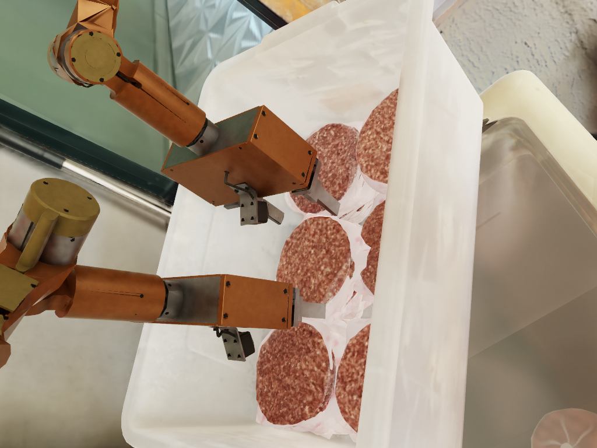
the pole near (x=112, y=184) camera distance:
103.9 cm
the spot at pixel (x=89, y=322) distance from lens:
86.3 cm
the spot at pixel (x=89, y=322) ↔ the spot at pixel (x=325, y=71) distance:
56.5 cm
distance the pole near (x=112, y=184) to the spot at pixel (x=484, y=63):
76.1 cm
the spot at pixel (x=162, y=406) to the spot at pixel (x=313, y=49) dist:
43.6 cm
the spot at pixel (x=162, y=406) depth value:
58.6 cm
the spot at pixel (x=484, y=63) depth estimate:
99.6 cm
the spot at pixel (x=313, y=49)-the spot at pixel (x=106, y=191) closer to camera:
The spot at pixel (x=313, y=49)
